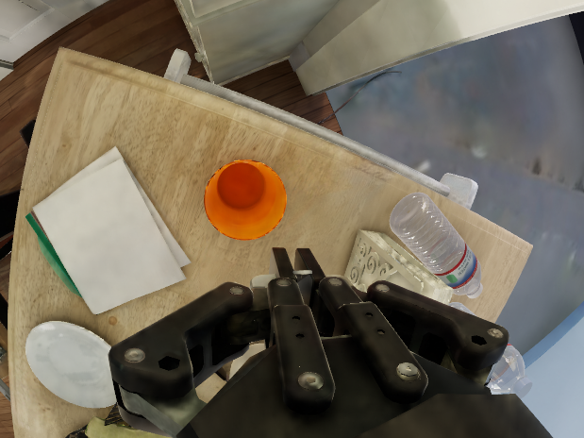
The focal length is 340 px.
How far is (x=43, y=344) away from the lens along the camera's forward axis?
384mm

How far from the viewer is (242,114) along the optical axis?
369 mm

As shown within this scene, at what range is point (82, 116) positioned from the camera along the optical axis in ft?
1.074

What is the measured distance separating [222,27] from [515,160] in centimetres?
164.0

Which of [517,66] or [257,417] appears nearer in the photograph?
[257,417]

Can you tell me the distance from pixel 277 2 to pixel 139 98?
0.285 meters

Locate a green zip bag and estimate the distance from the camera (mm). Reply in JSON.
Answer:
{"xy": [49, 248], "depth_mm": 357}

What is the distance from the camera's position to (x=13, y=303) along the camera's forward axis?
14.52 inches

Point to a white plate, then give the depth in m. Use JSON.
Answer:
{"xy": [52, 359], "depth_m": 0.397}

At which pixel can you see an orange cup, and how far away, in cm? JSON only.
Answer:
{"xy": [241, 203], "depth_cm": 39.1}

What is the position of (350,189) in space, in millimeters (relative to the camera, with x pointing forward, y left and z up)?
(415, -73, 36)

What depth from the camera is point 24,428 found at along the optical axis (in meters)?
0.430

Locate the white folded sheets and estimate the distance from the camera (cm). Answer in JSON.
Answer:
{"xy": [118, 213], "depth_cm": 36.4}

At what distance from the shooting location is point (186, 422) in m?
0.069

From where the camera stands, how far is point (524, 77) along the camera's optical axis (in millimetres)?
1395

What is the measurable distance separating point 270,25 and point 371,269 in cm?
49.7

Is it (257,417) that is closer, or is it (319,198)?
(257,417)

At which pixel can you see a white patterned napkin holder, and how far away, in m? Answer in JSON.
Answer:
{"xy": [411, 277], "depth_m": 0.304}

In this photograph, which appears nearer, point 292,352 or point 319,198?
point 292,352

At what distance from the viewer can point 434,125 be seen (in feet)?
4.472

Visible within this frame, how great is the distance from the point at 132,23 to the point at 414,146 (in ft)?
4.124

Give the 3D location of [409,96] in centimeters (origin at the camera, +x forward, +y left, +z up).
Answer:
(131.1, -50.9, 50.4)
